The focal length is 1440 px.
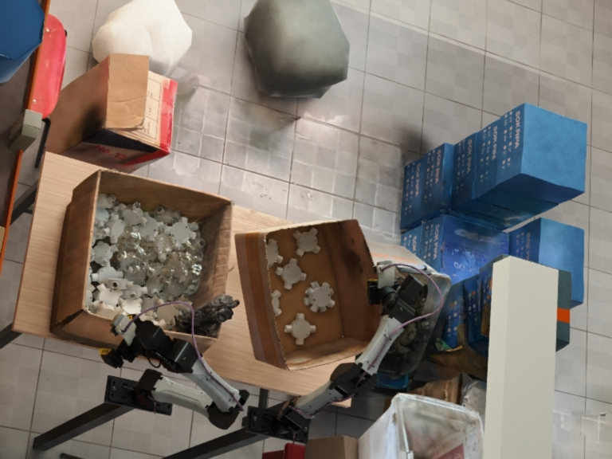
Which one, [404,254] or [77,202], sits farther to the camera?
[404,254]

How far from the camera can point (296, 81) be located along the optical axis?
5.763 metres

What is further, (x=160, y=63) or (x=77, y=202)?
(x=160, y=63)

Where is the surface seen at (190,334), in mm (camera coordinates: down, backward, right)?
(318, -4377, -350)

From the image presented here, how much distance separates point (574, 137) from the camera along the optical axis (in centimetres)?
557.0

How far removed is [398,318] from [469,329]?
1319mm

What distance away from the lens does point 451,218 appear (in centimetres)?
581.4

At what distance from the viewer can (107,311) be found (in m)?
4.453

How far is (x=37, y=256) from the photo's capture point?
4494 millimetres

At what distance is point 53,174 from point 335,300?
0.992m

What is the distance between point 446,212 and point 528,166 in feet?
1.709

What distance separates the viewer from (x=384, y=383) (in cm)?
546.6

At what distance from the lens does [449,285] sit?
5.447 meters

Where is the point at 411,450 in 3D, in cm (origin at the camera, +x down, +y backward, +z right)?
(81.8, -533.4, 39.1)

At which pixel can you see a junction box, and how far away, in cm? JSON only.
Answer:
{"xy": [100, 249], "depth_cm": 454.3}

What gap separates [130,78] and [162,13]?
613 millimetres

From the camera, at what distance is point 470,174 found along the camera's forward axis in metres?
5.745

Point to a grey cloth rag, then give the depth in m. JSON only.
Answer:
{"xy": [214, 313], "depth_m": 4.350}
